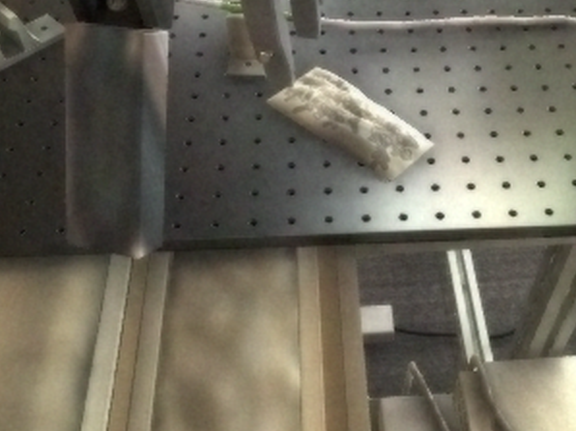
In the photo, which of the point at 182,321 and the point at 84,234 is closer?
the point at 84,234

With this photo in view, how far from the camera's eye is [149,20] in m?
0.270

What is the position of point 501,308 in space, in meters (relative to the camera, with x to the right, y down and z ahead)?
(0.411, 0.179, 1.330)

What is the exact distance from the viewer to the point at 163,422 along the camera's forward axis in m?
0.418

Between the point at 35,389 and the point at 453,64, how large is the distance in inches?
15.25

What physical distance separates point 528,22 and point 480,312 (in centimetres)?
59.0

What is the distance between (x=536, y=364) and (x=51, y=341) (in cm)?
48.2

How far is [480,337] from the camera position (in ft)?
3.460

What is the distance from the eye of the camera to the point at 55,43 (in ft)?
2.016

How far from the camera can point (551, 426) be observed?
0.671m

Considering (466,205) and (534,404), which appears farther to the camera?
(534,404)

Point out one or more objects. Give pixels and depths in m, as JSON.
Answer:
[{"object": "white box", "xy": [567, 389], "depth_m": 0.693}]

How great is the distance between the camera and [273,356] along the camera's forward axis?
1.435 feet

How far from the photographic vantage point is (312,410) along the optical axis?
412mm

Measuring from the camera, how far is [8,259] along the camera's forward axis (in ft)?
1.635

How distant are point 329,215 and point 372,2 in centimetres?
24.5

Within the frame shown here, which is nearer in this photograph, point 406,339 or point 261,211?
point 261,211

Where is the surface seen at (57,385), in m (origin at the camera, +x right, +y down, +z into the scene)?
(-0.135, 0.101, 0.439)
